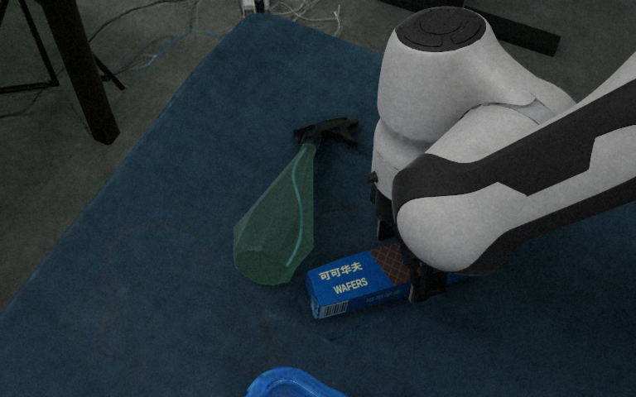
From the lens, the wafer box @ (346, 289) is about 76.1 cm away.
The green spray bottle @ (289, 224) has a depth from the camera of 75.7 cm.
Out of the surface at (421, 64) and the surface at (52, 309), closest to the camera is the surface at (421, 64).
When the surface at (290, 78) and the surface at (214, 213) are compared by camera distance, the farther is the surface at (290, 78).
The distance of the green spray bottle @ (289, 224) from the wafer box @ (346, 289) is about 9.7 cm.
Measured from the camera, the surface at (551, 320) is 79.7 cm away.
Measured in 3D, the distance from the surface at (214, 213) to the surface at (21, 343) is 26.5 cm.
Measured from the camera, the surface at (613, 329) is 79.4 cm away.
